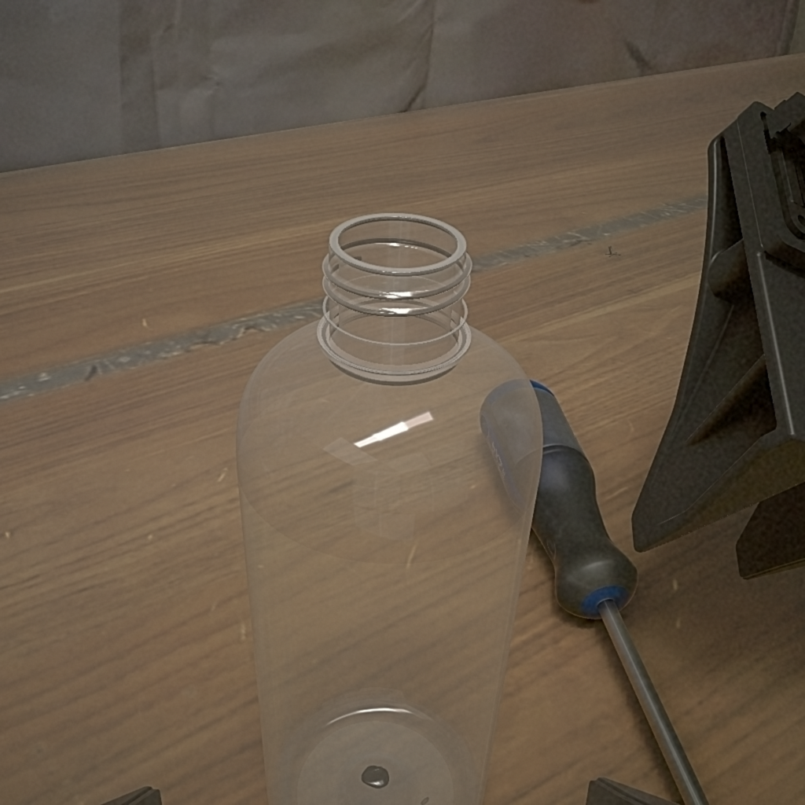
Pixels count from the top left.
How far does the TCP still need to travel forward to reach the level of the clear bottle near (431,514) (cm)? 2.2 cm
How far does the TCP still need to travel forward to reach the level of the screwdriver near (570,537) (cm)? 14.5 cm
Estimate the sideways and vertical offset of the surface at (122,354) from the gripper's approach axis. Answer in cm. left 12.2 cm, down 4.3 cm
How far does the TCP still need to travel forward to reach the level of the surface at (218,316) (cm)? 33.7 cm
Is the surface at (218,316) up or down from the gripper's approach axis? down
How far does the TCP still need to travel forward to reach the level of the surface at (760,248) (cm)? 10.7 cm
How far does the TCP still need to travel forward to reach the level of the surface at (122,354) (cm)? 29.8 cm
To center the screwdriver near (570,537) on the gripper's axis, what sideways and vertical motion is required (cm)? right 6.8 cm, down 4.9 cm
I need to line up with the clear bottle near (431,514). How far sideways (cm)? right 1.0 cm
